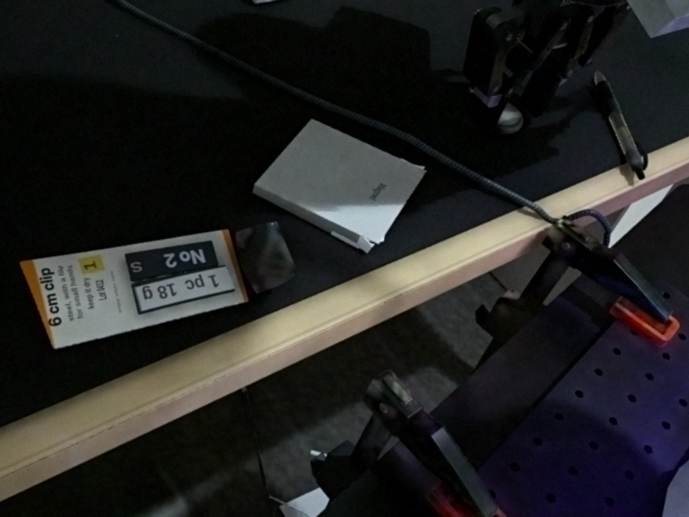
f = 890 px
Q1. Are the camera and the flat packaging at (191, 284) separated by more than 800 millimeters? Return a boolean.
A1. False

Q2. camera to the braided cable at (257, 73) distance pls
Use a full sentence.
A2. The braided cable at (257, 73) appears at a camera distance of 659 millimeters.

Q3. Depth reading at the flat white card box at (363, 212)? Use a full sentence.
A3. The camera is separated from the flat white card box at (363, 212) by 578 millimeters.

